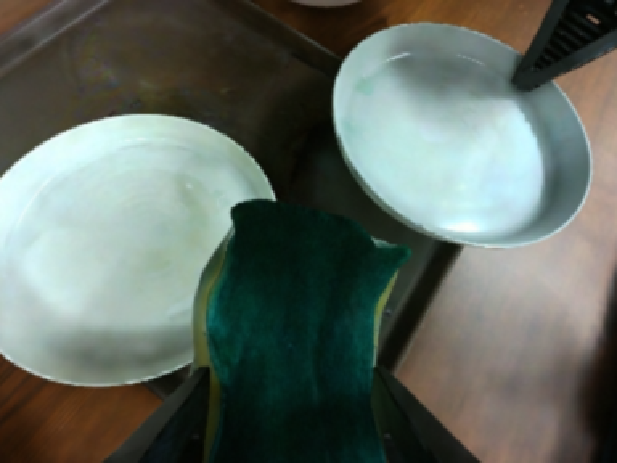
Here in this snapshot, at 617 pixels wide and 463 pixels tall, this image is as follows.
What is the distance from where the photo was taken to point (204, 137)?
218 millimetres

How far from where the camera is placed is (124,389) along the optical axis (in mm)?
173

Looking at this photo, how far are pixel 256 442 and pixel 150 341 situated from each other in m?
0.131

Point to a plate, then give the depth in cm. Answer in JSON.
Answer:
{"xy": [437, 150], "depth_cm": 21.3}

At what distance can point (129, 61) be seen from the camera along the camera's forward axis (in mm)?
244

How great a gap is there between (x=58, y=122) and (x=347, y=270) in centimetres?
27.3

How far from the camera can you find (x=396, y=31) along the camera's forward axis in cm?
22.3

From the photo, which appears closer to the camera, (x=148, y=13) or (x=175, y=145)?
(x=175, y=145)

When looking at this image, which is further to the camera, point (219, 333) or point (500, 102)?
point (500, 102)

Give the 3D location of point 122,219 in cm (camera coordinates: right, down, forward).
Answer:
(-13.4, -0.9, 19.2)

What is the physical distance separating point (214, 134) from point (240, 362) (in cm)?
18.6

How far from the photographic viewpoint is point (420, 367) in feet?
0.673

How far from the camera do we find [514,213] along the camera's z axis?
20.6 cm

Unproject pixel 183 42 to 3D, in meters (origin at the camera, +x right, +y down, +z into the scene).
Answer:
(-0.120, -0.180, 0.259)

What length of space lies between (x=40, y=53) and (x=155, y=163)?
15.9 centimetres

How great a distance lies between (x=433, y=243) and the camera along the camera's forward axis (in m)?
0.232

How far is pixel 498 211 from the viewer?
0.204m

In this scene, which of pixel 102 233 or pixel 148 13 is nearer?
pixel 102 233
